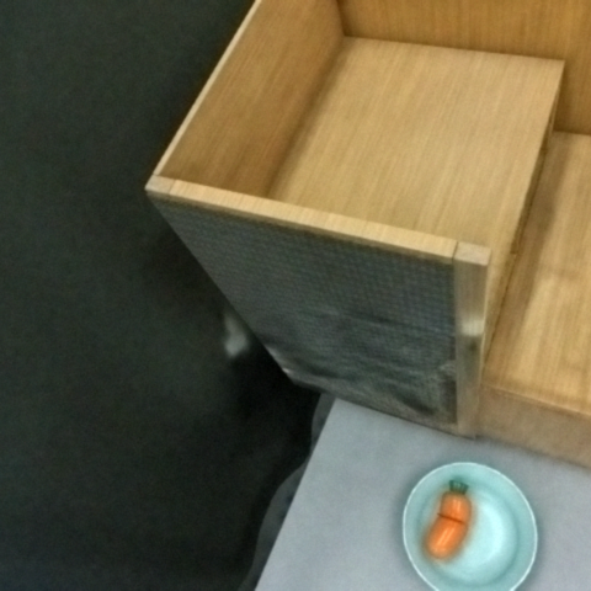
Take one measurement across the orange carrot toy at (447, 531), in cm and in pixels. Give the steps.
Physical size ≈ 7.7 cm
Opposite edges: (438, 558), (465, 484)
Apparent size = √((465 − 438)² + (558 − 484)²) = 79 px
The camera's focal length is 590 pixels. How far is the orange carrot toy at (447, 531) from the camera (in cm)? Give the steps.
Distance = focal length × physical size / apparent size = 590 × 7.7 / 79 = 57.5 cm
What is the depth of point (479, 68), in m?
0.55
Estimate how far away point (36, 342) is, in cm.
48.4
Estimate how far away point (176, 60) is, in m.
0.55
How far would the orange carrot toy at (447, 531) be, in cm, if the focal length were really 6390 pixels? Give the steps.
Distance = focal length × physical size / apparent size = 6390 × 7.7 / 79 = 622.8 cm
